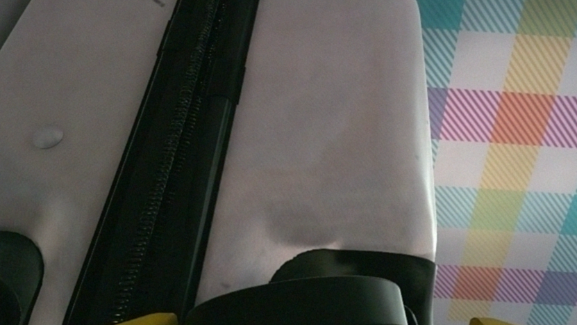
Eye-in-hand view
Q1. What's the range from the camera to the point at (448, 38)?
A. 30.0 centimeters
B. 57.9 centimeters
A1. B.

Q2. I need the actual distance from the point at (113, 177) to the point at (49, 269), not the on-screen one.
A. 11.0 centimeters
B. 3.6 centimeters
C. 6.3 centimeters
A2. B.

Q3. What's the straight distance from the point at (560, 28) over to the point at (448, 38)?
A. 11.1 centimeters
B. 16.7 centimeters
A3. B.

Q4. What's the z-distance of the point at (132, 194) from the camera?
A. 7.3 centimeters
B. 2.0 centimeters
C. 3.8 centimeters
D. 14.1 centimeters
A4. D.

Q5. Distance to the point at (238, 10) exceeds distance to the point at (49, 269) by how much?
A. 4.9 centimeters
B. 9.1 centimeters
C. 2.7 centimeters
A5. A.

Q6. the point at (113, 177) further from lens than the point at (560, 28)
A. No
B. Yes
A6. A.

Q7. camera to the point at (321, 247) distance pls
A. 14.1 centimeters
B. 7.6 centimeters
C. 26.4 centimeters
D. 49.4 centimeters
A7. A.

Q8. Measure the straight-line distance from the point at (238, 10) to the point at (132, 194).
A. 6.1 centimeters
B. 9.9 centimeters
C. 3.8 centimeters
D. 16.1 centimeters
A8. B.

